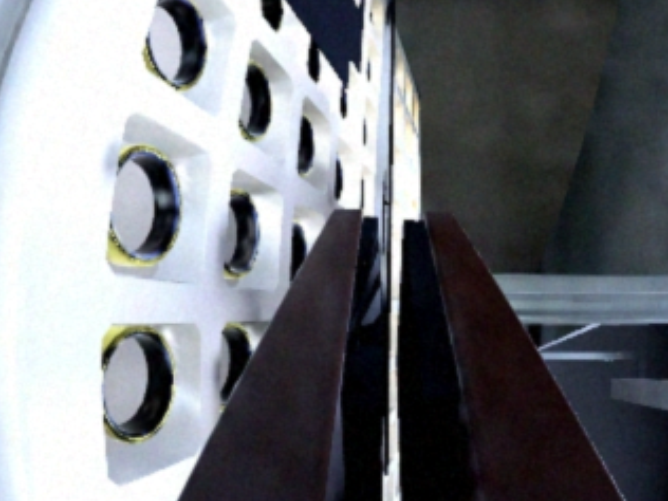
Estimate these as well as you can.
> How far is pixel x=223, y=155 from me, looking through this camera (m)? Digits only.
0.098
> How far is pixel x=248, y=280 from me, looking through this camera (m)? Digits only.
0.128
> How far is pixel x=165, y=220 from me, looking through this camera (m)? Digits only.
0.092
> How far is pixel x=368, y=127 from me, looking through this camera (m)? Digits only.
0.237
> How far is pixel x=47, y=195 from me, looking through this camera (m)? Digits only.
0.055
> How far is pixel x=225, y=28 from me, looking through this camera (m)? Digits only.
0.099
